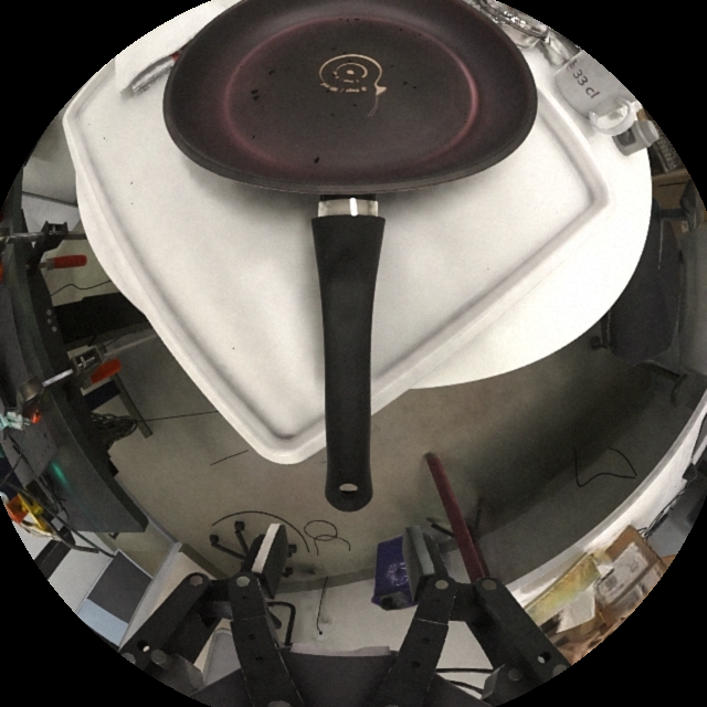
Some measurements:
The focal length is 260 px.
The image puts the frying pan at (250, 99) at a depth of 146 mm.
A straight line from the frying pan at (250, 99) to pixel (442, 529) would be 1572 mm long.
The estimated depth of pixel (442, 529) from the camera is 1083 mm.
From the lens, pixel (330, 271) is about 131 mm away.
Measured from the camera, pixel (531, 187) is 171 mm away.
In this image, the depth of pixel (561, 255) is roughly 162 mm.
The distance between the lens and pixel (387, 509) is 1171 mm.
